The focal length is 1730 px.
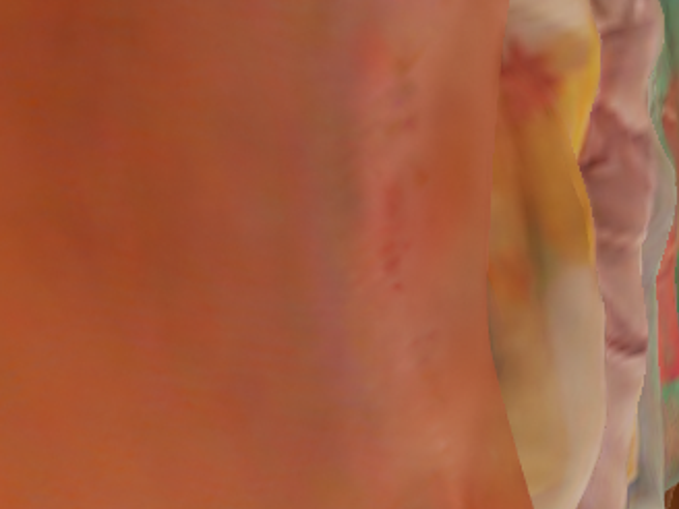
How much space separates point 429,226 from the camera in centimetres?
13.0

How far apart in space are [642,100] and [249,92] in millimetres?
149

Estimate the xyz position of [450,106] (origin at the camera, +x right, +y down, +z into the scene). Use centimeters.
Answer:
(0.8, -1.1, 12.8)

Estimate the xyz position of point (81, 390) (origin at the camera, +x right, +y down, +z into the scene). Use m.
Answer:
(-0.020, 0.011, 0.136)

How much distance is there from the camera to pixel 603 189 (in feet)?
0.856

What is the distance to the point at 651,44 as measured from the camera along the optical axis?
0.259 meters

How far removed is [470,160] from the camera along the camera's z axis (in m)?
0.132

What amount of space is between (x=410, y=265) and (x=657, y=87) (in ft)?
0.577

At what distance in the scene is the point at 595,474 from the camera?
280 mm

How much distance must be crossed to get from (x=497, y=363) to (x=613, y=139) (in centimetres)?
4.1

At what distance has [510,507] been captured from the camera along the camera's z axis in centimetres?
14.4

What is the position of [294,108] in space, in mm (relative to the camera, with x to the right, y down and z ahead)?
(-3, -10, 124)

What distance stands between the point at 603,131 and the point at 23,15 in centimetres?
14.8

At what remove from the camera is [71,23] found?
0.125 metres

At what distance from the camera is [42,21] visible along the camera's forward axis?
0.412ft

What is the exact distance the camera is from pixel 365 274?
128 mm

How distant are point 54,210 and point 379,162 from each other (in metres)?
0.025

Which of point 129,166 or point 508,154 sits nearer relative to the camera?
point 129,166

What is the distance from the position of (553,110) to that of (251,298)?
0.120 meters
